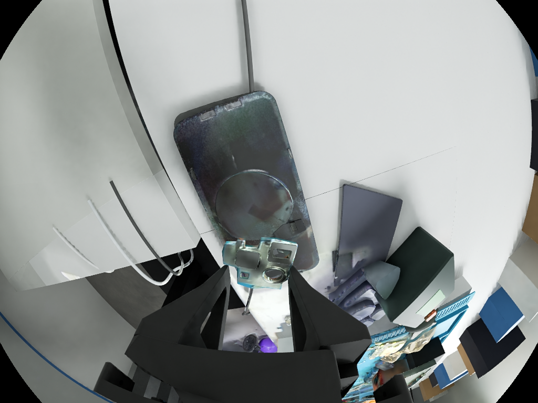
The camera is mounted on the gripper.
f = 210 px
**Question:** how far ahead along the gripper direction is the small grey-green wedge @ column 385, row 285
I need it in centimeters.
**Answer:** 1.4 cm

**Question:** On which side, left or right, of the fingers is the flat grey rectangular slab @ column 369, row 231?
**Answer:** right

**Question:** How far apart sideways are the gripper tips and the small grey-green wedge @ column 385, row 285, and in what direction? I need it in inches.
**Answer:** right: 4.5 in

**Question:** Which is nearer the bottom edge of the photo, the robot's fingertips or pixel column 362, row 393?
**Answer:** pixel column 362, row 393

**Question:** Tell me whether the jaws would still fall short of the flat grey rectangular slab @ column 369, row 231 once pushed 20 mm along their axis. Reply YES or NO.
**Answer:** YES

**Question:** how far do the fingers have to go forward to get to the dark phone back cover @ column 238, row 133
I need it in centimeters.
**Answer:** 4.0 cm

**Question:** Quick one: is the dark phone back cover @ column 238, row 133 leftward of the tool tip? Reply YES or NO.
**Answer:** YES

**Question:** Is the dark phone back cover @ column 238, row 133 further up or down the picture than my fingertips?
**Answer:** up

